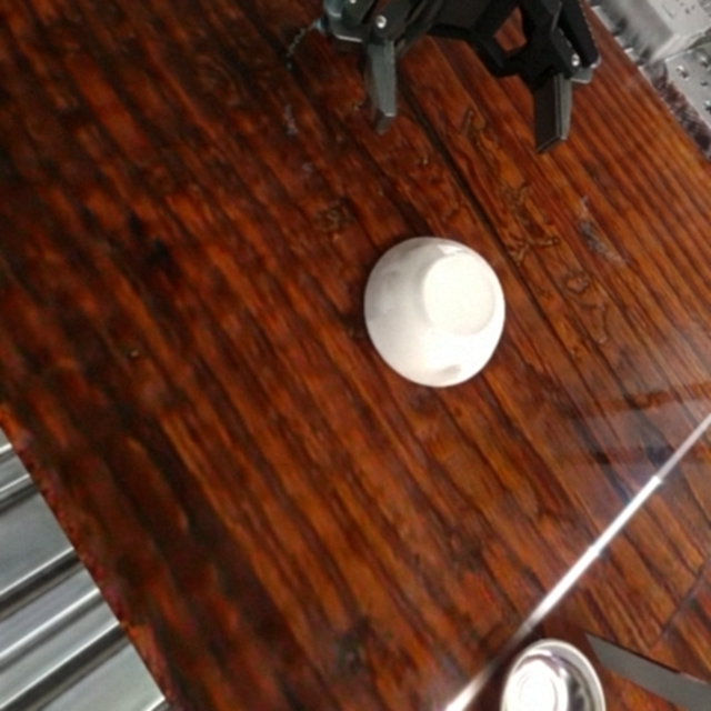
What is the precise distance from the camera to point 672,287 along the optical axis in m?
0.35

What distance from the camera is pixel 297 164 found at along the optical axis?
0.28m

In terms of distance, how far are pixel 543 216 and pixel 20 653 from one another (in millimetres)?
409

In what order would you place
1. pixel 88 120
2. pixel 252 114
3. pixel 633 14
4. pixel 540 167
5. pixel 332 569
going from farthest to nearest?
pixel 633 14, pixel 540 167, pixel 252 114, pixel 88 120, pixel 332 569

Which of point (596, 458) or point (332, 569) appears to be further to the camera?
point (596, 458)

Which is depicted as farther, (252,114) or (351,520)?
(252,114)

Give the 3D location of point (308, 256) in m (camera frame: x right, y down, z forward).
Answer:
(-0.030, -0.063, 0.263)

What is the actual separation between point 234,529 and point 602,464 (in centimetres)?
24.2

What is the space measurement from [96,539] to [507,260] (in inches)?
11.97

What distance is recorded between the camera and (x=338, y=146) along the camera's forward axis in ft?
0.96

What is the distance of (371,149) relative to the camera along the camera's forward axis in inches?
11.81

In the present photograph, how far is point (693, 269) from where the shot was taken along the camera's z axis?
1.197 ft

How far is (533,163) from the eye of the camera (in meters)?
0.34

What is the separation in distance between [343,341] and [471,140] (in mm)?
206

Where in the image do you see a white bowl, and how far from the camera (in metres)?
(449,337), 0.235 metres

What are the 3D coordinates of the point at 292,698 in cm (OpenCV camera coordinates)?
(-3.0, 16.4, 19.8)

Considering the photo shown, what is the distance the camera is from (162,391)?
0.22m

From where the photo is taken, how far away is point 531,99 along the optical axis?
1.197 ft
